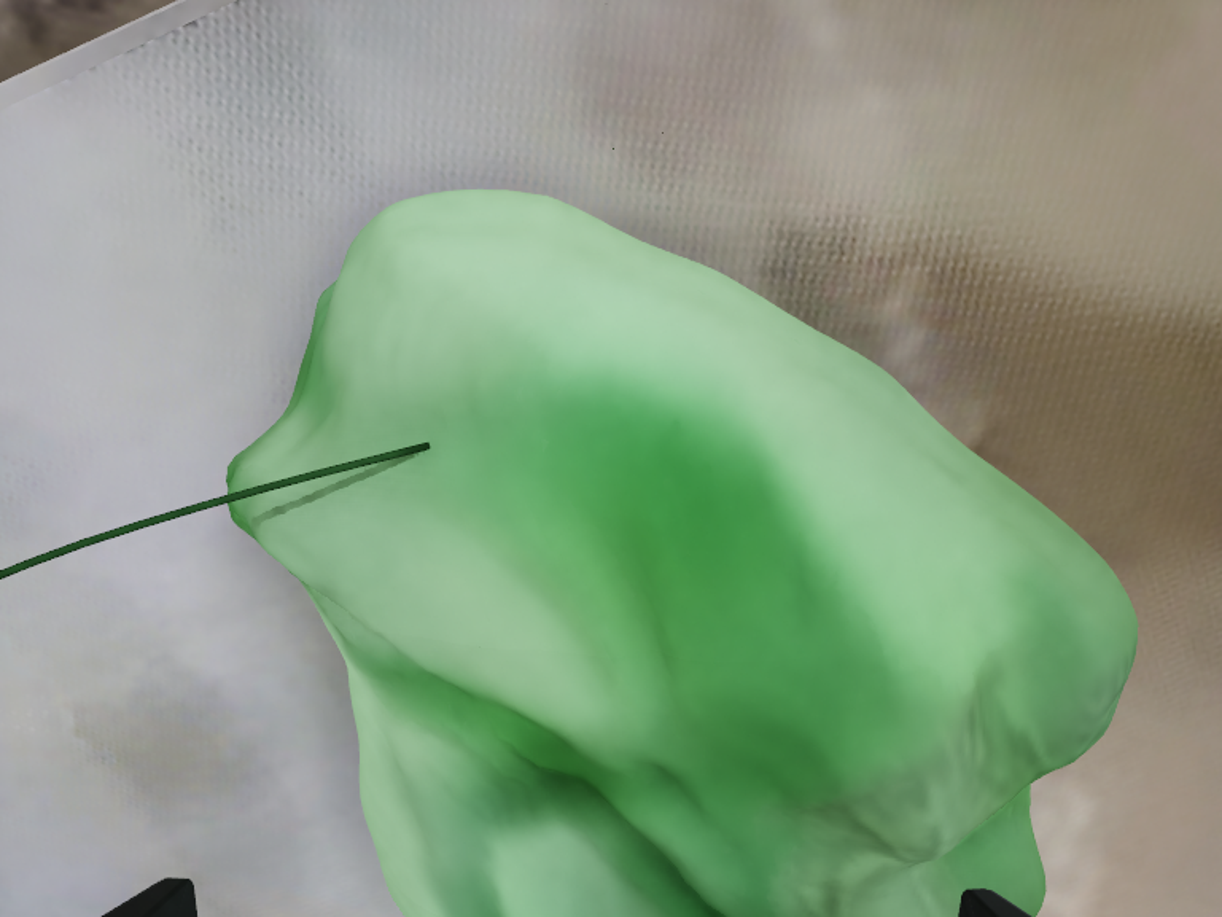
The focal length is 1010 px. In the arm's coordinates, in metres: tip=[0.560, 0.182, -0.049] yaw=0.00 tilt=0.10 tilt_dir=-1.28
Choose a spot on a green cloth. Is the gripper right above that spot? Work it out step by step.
Green cloth: at (831, 615)
Going straight down, the gripper lands at: (577, 755)
Gap right in the picture ~ 0.028 m
Gap up in the picture ~ 0.029 m
Picture right, in the arm's axes = (cos(yaw), sin(yaw)) = (cos(0.00), sin(0.00)) = (1.000, 0.000)
Picture up, in the arm's axes = (-sin(yaw), cos(yaw)) = (0.000, 1.000)
Move = gap right * picture right + gap up * picture up = 0.028 * (1.000, 0.000) + 0.029 * (0.000, 1.000) = (0.028, 0.029) m
Target = tip + move = (0.560, 0.182) + (0.028, 0.029) = (0.588, 0.211) m
Distance to move = sqrt(0.028**2 + 0.029**2) = 0.040 m
Lined up (within 0.02 m)? 0.040 >= 0.02, so no
